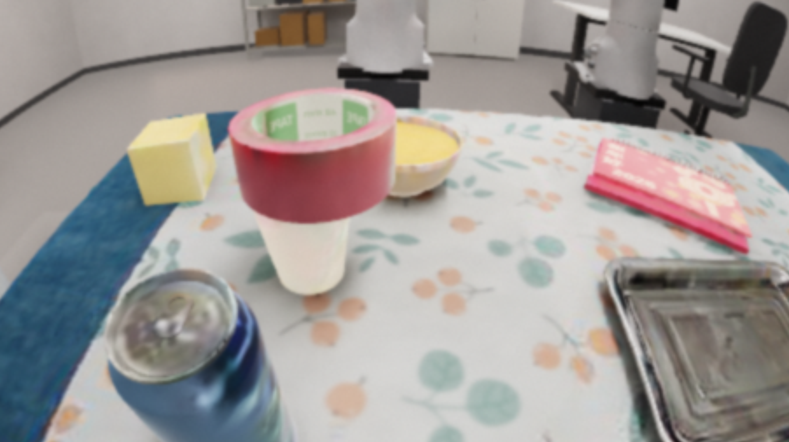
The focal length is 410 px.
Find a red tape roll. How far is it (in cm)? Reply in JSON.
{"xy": [314, 158], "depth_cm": 20.9}
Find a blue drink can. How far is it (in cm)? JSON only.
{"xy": [179, 372], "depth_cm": 12.0}
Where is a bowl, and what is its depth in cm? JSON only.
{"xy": [422, 177], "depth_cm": 36.3}
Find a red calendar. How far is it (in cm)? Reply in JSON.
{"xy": [695, 193], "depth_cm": 39.6}
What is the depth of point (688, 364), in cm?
23.0
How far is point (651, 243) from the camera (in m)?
0.343
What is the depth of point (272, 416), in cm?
15.9
